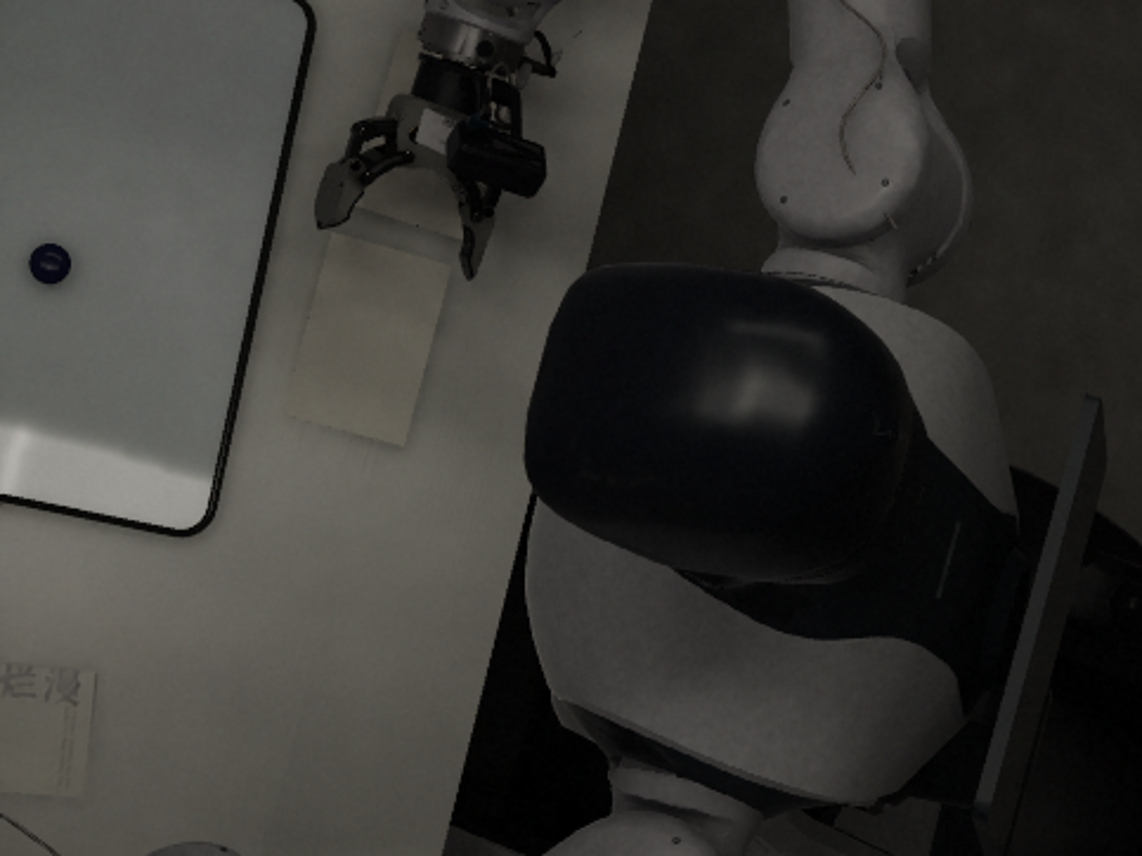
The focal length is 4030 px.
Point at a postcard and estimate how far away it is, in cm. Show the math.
Pixel: (372, 282)
Edges: (343, 429), (392, 248)
Apparent size = √((392 − 343)² + (429 − 248)²) = 188 px
Real size ≈ 14.2 cm
Depth = focal length × real size / apparent size = 4030 × 14.2 / 188 = 304.4 cm
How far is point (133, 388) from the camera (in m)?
2.946
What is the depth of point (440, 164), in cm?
287.8
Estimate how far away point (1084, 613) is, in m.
3.449
